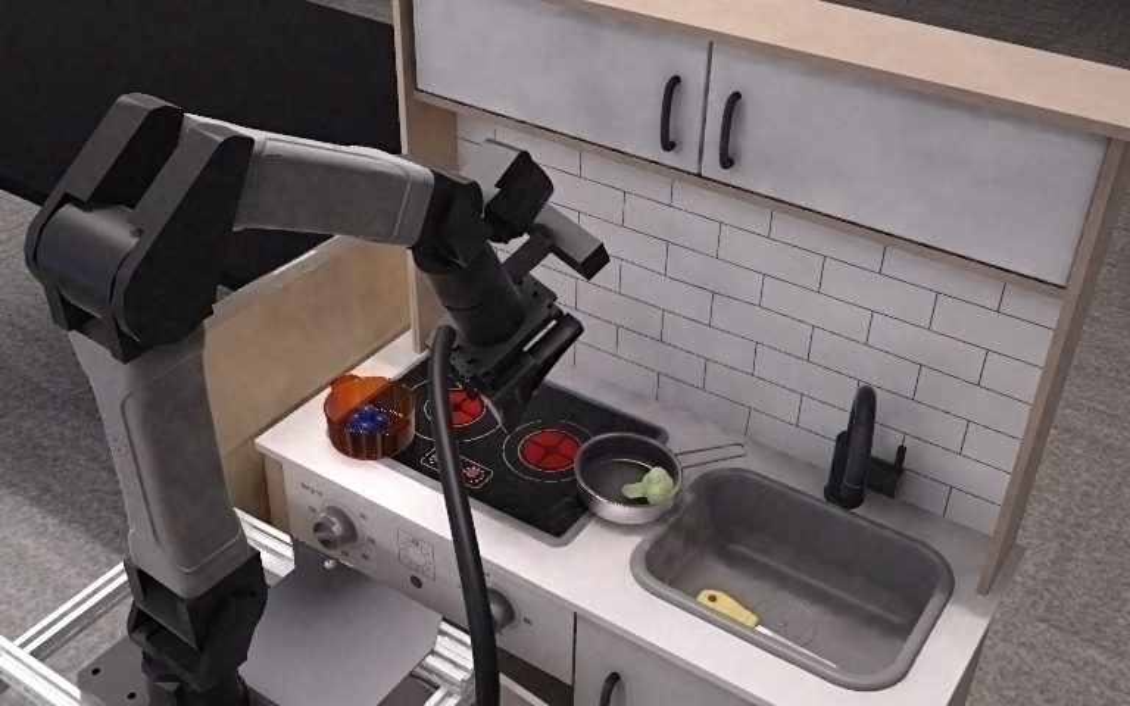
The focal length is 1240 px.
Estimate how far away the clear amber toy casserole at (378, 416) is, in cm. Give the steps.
Actual size ≈ 8.2 cm
Endpoints: (325, 416), (414, 416)
Apparent size = 414 − 325 = 89 px
Depth = focal length × actual size / apparent size = 1240 × 8.2 / 89 = 114.2 cm
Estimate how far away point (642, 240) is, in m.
1.154
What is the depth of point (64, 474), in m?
2.156
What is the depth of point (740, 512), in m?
1.160
